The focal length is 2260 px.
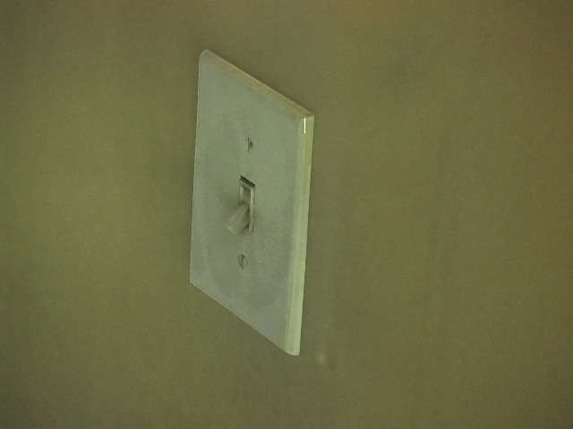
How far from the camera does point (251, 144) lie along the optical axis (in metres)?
1.024

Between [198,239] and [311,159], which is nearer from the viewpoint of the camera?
[311,159]

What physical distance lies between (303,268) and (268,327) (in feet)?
0.138

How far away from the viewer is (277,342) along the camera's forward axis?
1045mm

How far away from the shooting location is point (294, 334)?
103.8 cm

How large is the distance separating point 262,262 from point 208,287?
5.0 cm

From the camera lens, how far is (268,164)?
101.6 centimetres

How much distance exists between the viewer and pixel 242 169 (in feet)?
3.398

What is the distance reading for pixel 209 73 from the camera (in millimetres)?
1033

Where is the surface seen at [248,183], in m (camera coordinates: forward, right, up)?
(1.034, -0.017, 0.014)

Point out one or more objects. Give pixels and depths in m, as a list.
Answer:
- light switch toggle (239, 217): 1.037 m
- light switch plate (253, 261): 1.047 m

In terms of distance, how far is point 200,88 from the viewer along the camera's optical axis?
104.1 centimetres

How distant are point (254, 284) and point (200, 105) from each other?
0.087 meters

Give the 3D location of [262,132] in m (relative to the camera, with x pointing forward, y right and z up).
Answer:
(1.013, -0.011, 0.037)

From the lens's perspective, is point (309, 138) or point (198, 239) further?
point (198, 239)

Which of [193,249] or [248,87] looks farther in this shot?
[193,249]

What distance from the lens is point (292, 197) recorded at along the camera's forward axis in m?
1.006

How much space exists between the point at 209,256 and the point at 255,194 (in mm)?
55
